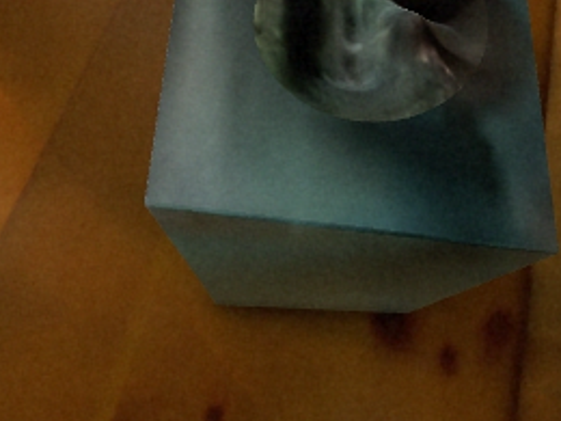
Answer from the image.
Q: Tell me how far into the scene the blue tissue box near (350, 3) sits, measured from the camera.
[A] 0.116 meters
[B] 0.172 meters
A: A
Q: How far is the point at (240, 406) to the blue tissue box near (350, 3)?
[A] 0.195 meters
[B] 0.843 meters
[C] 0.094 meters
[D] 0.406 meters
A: A
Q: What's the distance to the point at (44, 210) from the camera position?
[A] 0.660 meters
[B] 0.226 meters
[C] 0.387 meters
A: B
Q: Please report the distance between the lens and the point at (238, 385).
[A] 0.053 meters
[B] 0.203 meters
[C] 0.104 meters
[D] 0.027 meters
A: B
